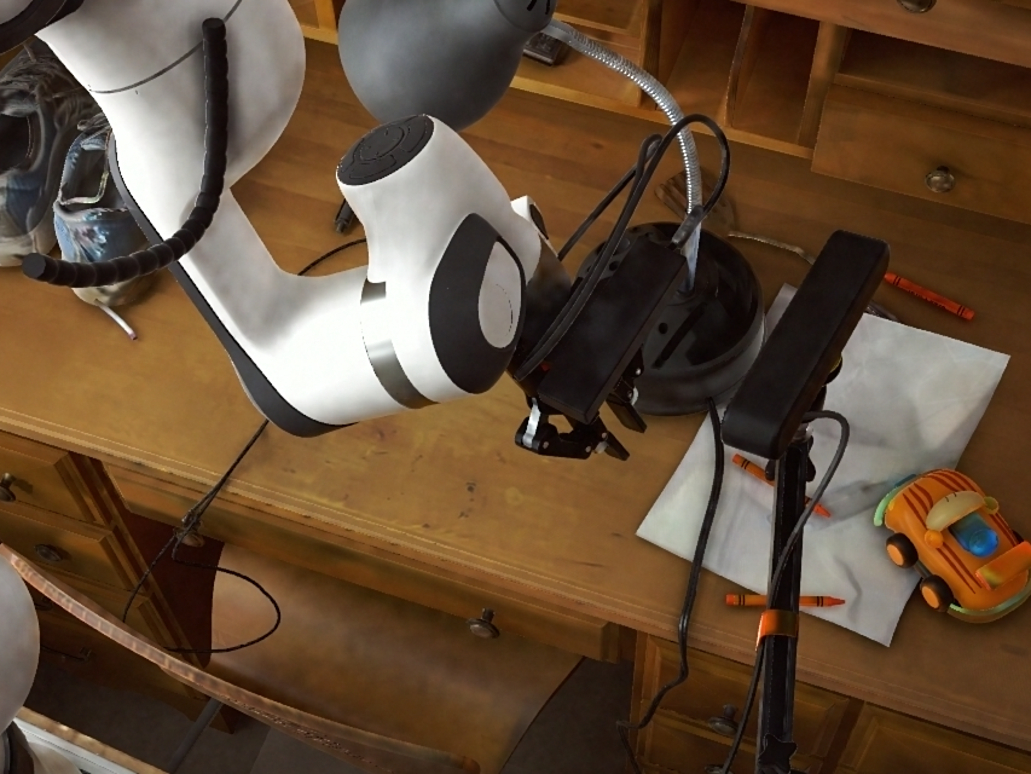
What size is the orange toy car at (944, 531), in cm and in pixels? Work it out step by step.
Actual span ~ 13.0 cm
Edges: (902, 480), (1010, 610)
Span in the image = sqrt((1010 - 902)**2 + (610 - 480)**2) = 169 px
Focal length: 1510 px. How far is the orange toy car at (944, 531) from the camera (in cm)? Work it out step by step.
Distance = focal length * actual span / span in the image = 1510 * 13.0 / 169 = 116.2 cm
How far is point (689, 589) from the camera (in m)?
1.168
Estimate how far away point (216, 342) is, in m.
1.322
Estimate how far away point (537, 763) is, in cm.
185.9
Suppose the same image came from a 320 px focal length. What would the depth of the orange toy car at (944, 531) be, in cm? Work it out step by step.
Distance = focal length * actual span / span in the image = 320 * 13.0 / 169 = 24.6 cm
